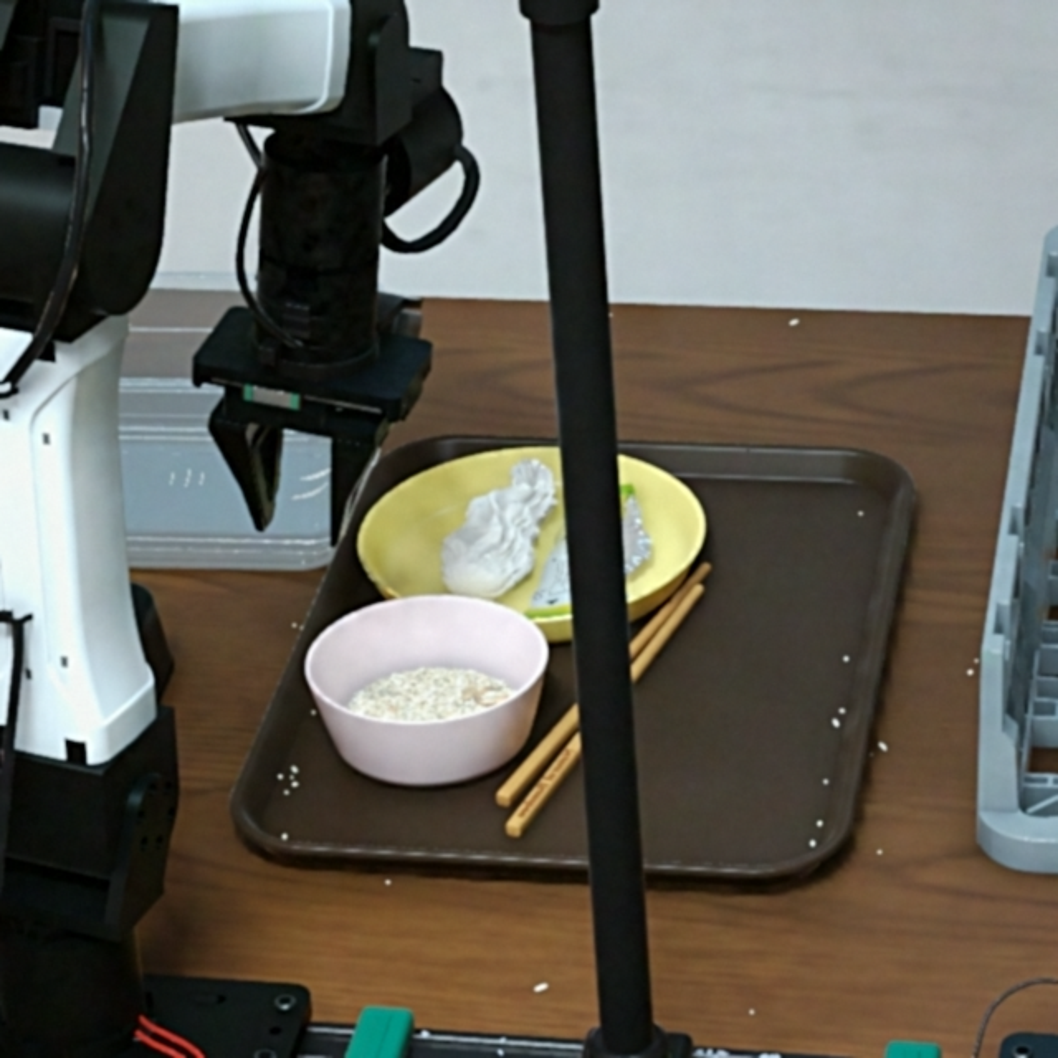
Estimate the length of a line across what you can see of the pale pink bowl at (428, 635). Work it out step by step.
Actual size ≈ 11.0 cm
Edges: (312, 691), (540, 691)
Size in pixels = 540 − 312 = 228 px
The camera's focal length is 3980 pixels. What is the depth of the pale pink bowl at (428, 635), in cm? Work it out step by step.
Distance from the camera = focal length × actual size / size in pixels = 3980 × 11.0 / 228 = 192.0 cm
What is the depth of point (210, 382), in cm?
186.7
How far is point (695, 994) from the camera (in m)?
1.789
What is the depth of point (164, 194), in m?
1.599
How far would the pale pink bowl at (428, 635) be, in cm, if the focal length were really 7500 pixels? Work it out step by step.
Distance from the camera = focal length × actual size / size in pixels = 7500 × 11.0 / 228 = 361.8 cm
